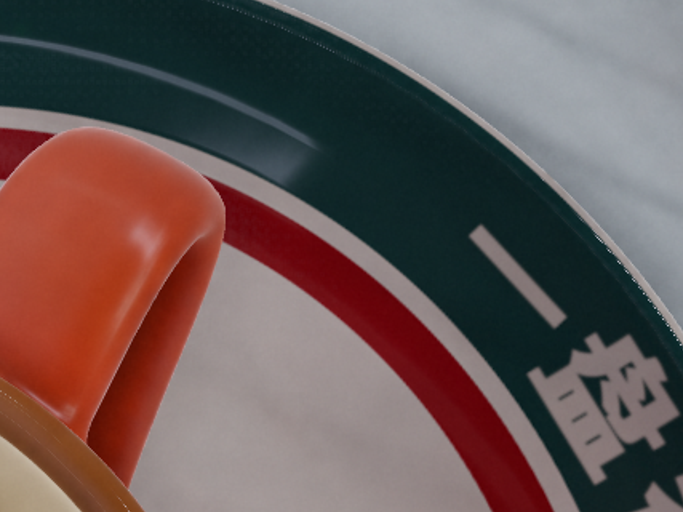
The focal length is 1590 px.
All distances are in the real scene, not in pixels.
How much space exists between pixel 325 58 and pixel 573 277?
1.55 inches

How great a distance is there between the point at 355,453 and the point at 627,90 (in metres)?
0.07

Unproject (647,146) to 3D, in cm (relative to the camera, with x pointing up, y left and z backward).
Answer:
(1.5, -4.1, -21.9)

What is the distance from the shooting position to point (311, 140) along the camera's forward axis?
7.72 inches

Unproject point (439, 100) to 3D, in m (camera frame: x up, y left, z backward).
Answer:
(0.019, -0.012, -0.191)

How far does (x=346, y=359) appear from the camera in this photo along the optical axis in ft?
0.65

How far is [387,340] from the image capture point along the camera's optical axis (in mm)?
196

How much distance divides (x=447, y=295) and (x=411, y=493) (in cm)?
2.4

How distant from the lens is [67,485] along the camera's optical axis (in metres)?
0.09

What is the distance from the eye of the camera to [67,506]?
3.80 inches

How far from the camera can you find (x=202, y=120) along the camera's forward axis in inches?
7.79

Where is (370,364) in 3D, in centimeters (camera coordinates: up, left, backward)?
(-1.3, -0.3, -19.6)

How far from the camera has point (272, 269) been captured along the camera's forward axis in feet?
0.65

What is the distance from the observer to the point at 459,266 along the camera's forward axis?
19.3 centimetres

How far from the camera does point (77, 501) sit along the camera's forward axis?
9.0cm
